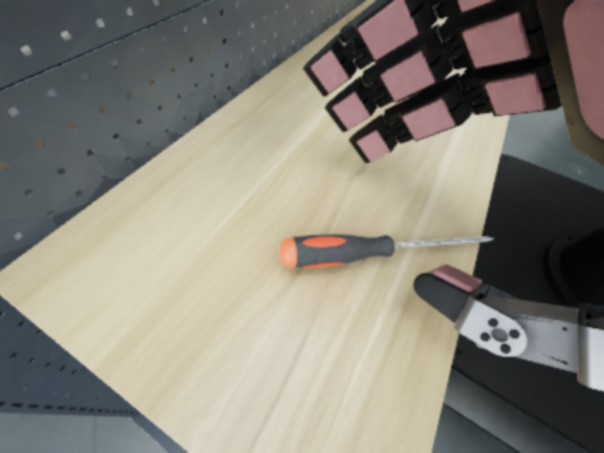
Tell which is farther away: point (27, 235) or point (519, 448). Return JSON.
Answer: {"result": "point (519, 448)"}
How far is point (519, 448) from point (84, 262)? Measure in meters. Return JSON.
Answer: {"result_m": 0.673}
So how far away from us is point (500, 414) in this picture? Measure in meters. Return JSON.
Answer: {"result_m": 0.509}
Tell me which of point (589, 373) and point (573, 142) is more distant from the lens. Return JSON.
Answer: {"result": "point (573, 142)"}
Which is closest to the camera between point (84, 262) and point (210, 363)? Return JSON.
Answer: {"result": "point (210, 363)"}
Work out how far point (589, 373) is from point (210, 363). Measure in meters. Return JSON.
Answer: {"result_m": 0.180}
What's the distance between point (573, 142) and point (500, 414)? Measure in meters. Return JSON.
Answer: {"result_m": 0.547}
